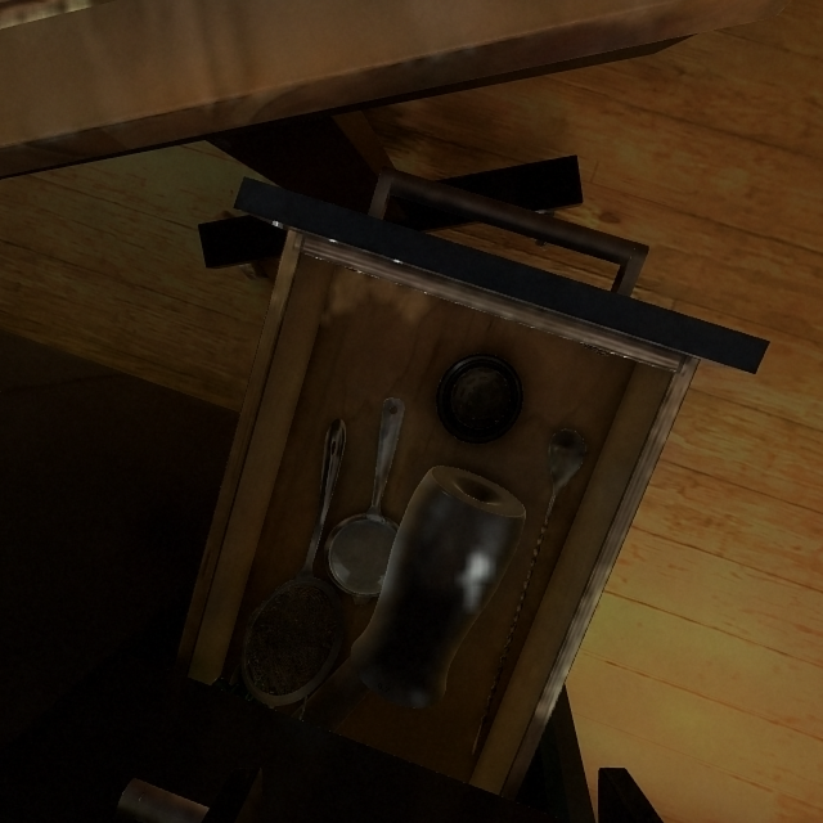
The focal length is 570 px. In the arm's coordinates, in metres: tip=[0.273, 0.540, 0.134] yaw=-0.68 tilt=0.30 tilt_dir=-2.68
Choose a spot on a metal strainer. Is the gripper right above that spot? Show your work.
Metal strainer: at (343, 556)
Where the gripper would land: (461, 509)
Error right in the image ≈ -0.094 m
Error up in the image ≈ -0.060 m
Image right, in the arm's axes = (cos(yaw), sin(yaw)) = (cos(-0.68), sin(-0.68)) = (0.778, -0.629)
Image up, in the arm's axes = (-sin(yaw), cos(yaw)) = (0.629, 0.778)
Move = error right * image right + error up * image up = -0.094 * (0.778, -0.629) + (-0.060) * (0.629, 0.778) = (-0.111, 0.012) m
New position = tip + move = (0.273, 0.540) + (-0.111, 0.012) = (0.162, 0.552) m
Length of the move = sqrt((-0.111)^2 + 0.012^2) = 0.112 m
Lined up (within 0.02 m)? 0.112 >= 0.02, so no
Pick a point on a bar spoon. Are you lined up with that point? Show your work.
Bar spoon: at (569, 448)
Where the gripper would land: (461, 509)
Error right in the image ≈ 0.079 m
Error up in the image ≈ 0.026 m
Image right, in the arm's axes = (cos(yaw), sin(yaw)) = (cos(-0.68), sin(-0.68)) = (0.778, -0.629)
Image up, in the arm's axes = (-sin(yaw), cos(yaw)) = (0.629, 0.778)
Move = error right * image right + error up * image up = 0.079 * (0.778, -0.629) + 0.026 * (0.629, 0.778) = (0.078, -0.029) m
New position = tip + move = (0.273, 0.540) + (0.078, -0.029) = (0.351, 0.511) m
Length of the move = sqrt(0.078^2 + (-0.029)^2) = 0.083 m
Lined up (within 0.02 m)? 0.083 >= 0.02, so no
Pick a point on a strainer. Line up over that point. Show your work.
Strainer: at (305, 576)
Where the gripper would land: (461, 509)
Error right in the image ≈ -0.127 m
Error up in the image ≈ -0.081 m
Image right, in the arm's axes = (cos(yaw), sin(yaw)) = (cos(-0.68), sin(-0.68)) = (0.778, -0.629)
Image up, in the arm's axes = (-sin(yaw), cos(yaw)) = (0.629, 0.778)
Move = error right * image right + error up * image up = -0.127 * (0.778, -0.629) + (-0.081) * (0.629, 0.778) = (-0.150, 0.017) m
New position = tip + move = (0.273, 0.540) + (-0.150, 0.017) = (0.123, 0.557) m
Length of the move = sqrt((-0.150)^2 + 0.017^2) = 0.151 m
Lined up already (within 0.02 m)? 0.151 >= 0.02, so no
